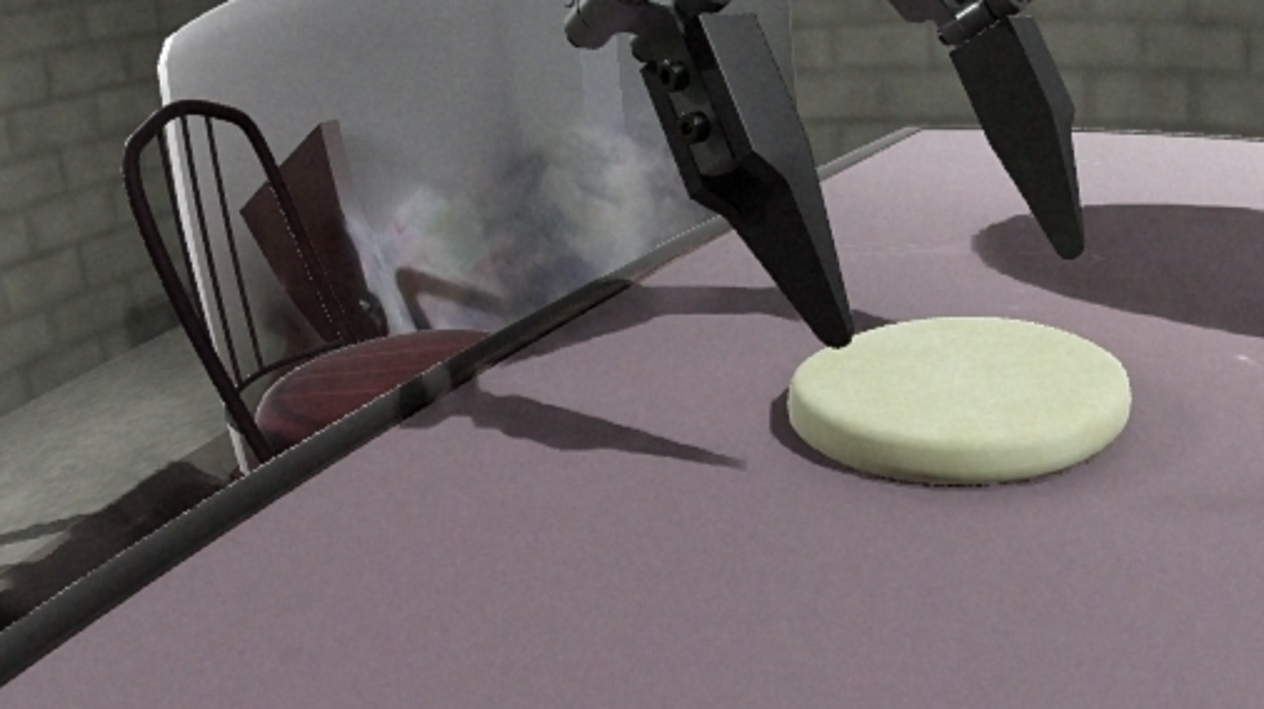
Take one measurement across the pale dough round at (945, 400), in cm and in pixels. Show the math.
Physical span ≈ 7.0 cm
Endpoints: (790, 400), (1130, 400)
Apparent span = 1130 − 790 = 340 px
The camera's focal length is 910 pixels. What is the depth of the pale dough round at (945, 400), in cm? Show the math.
Distance from the camera = focal length × physical span ÷ apparent span = 910 × 7.0 ÷ 340 = 18.7 cm
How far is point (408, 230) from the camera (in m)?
1.371
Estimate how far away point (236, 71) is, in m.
1.339
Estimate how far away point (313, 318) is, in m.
1.426
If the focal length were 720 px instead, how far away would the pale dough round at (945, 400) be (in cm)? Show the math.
Distance from the camera = focal length × physical span ÷ apparent span = 720 × 7.0 ÷ 340 = 14.8 cm
